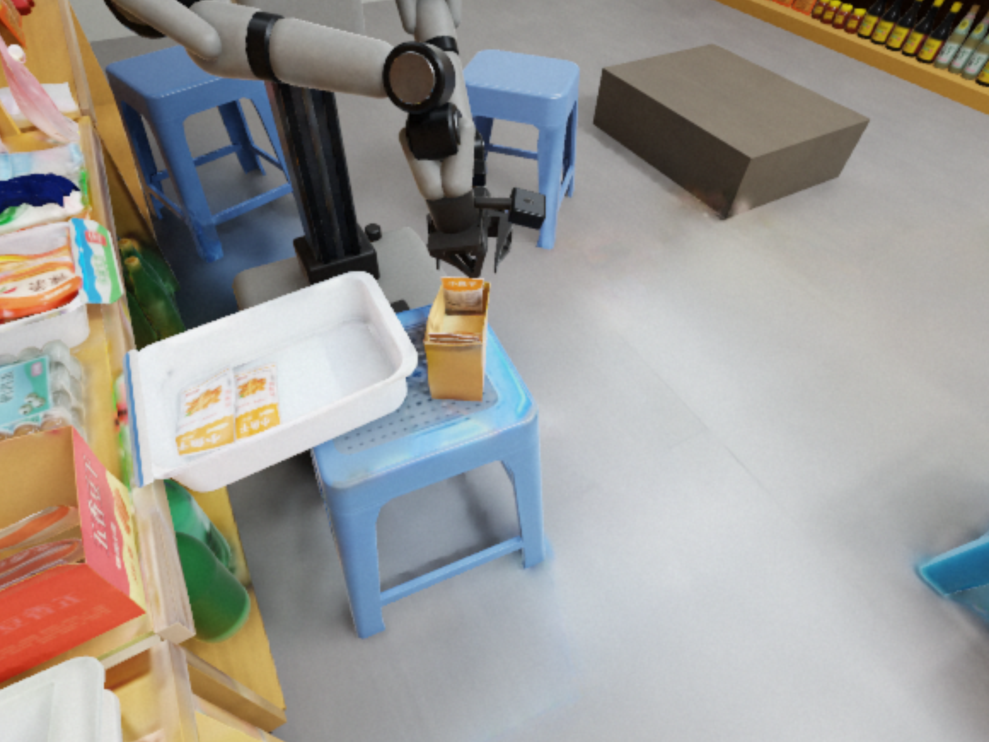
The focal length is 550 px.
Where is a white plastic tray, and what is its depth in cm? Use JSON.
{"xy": [324, 364], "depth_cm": 78.1}
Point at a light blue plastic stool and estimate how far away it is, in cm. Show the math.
Location: (413, 447)
Opposite edges: (320, 491), (538, 434)
Size in the image = √((538 − 320)² + (491 − 434)²) = 225 px
Physical size ≈ 29.5 cm
Depth = focal length × physical size ÷ size in the image = 550 × 29.5 ÷ 225 = 72.1 cm
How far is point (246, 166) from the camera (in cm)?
192.2
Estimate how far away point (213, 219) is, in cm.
156.7
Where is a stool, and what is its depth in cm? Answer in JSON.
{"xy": [503, 84], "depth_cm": 146.4}
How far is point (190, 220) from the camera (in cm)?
153.7
